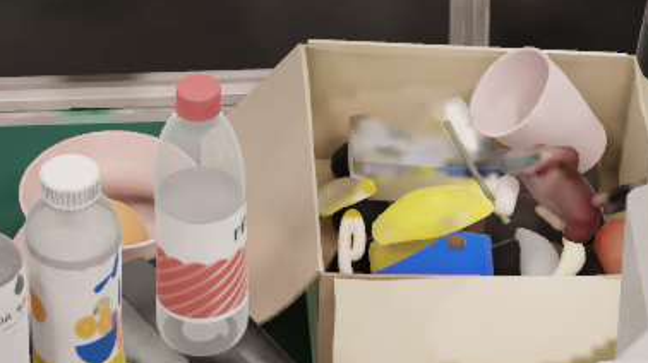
depth reading for the dark red toy @ (547, 180) (meters): 2.92
depth reading for the clear plastic bottle @ (210, 151) (meters): 2.61
depth reading for the spot at pixel (333, 77) (meters): 3.02
depth reading for the spot at pixel (618, 279) (meters): 2.79
depth reading for the spot at pixel (331, 230) (meters): 3.00
depth reading for the spot at pixel (597, 124) (meters): 2.99
distance from camera to the spot at pixel (472, 202) (meters): 2.89
depth reading for the spot at pixel (318, 300) (meters): 2.81
